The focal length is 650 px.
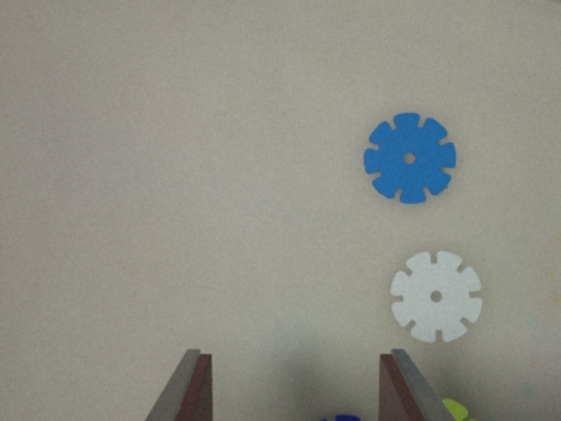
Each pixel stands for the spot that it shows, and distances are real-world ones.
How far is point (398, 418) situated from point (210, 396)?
4.8 centimetres

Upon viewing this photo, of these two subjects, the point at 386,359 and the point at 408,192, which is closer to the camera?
the point at 386,359

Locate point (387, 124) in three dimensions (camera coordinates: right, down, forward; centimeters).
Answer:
(3.9, -3.1, 23.6)

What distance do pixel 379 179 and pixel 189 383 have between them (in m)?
0.119

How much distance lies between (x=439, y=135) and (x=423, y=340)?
2.93 inches

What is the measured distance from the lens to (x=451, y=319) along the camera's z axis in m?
0.233

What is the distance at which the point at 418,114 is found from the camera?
0.236 metres

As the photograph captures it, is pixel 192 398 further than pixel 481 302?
No

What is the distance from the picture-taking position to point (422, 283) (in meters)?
0.234

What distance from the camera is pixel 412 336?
233 millimetres

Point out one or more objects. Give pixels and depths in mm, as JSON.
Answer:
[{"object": "blue snowflake block", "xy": [399, 171], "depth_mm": 236}, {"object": "white snowflake block", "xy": [467, 281], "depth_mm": 233}]

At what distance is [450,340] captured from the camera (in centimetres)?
23.3

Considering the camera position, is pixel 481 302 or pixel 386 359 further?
pixel 481 302

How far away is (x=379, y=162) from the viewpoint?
0.236 metres

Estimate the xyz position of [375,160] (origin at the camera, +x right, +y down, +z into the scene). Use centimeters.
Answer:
(3.5, -1.8, 23.6)

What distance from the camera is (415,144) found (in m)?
0.236

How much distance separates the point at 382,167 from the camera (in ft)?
0.774
